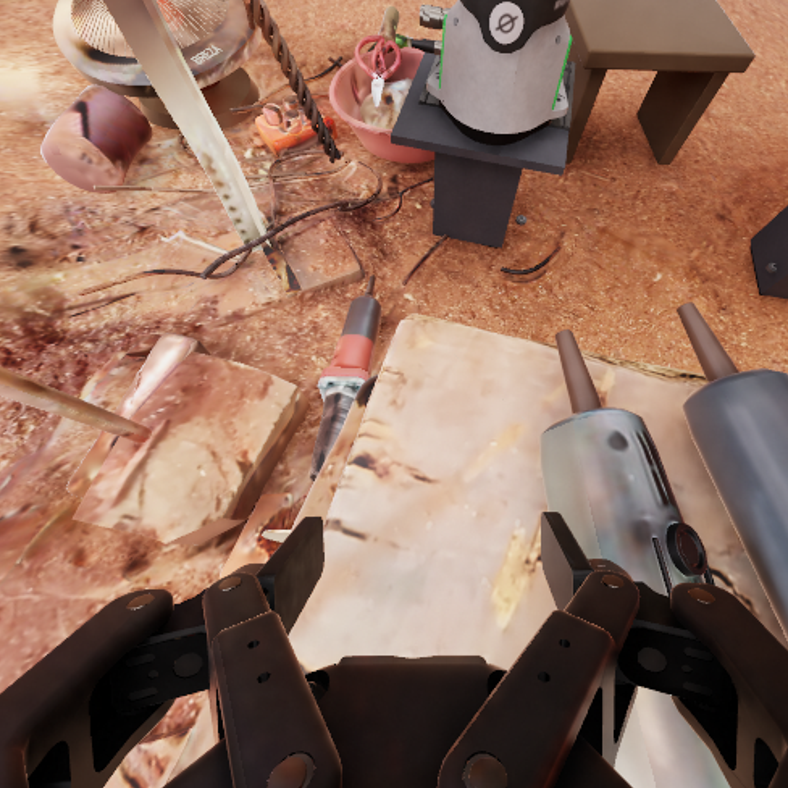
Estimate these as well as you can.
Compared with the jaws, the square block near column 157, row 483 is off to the left.
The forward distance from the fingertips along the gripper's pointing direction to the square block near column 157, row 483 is 25.2 cm.
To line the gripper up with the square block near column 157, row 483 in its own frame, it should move 31.4 cm left and 8.4 cm down.
